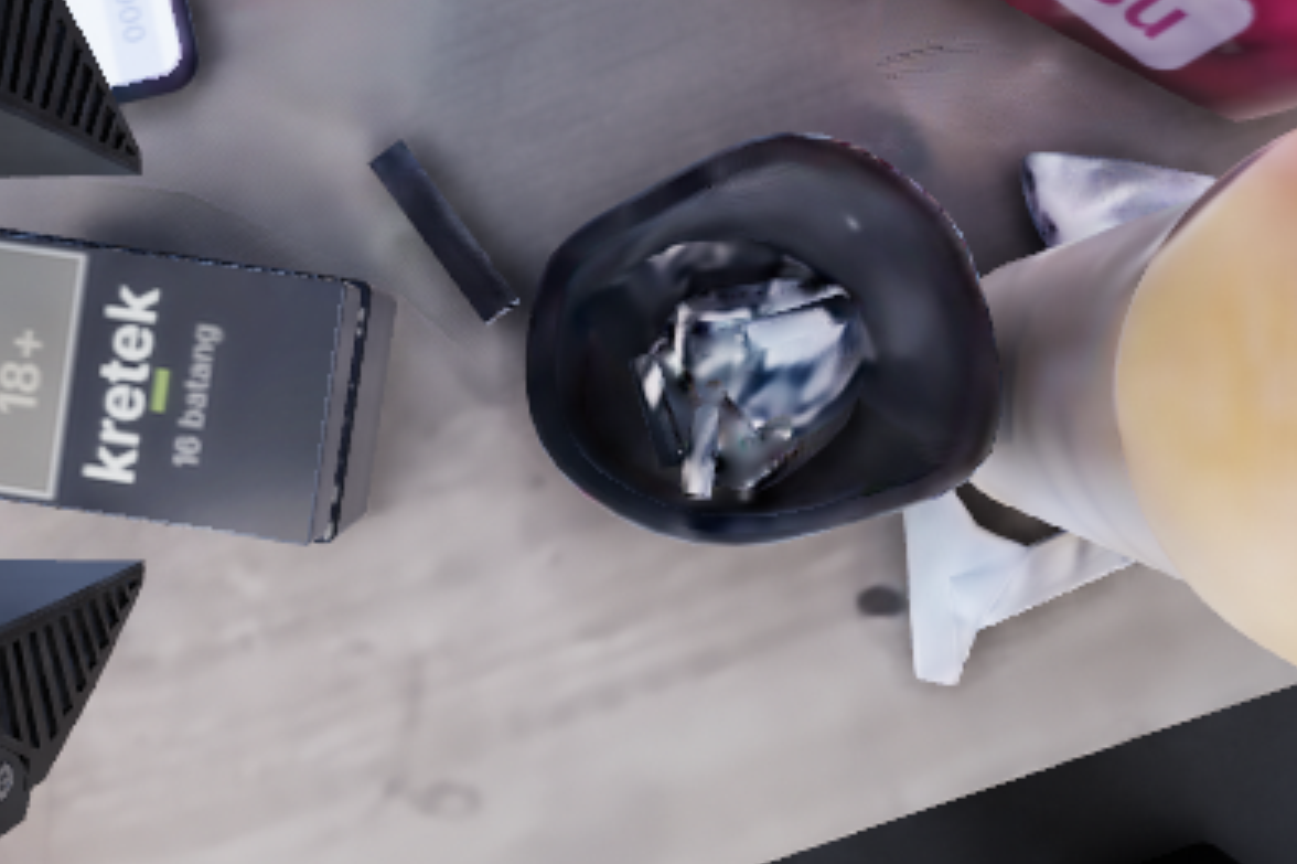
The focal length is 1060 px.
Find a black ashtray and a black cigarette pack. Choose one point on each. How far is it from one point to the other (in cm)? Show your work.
Black ashtray: at (928, 322), depth ≈ 21.9 cm
Black cigarette pack: at (54, 395), depth ≈ 21.9 cm
Offset in the image plane ≈ 18.2 cm
Depth offset = 21.9 - 21.9 = 0.0 cm
Total distance = √(offset in the image plane² + depth offset²) = √(18.2² + 0.0²) = 18.2 cm
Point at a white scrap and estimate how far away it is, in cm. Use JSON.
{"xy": [947, 564], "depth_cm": 26.2}
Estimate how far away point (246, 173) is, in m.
0.275
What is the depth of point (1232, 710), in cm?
62.1
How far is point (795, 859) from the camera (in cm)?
63.2
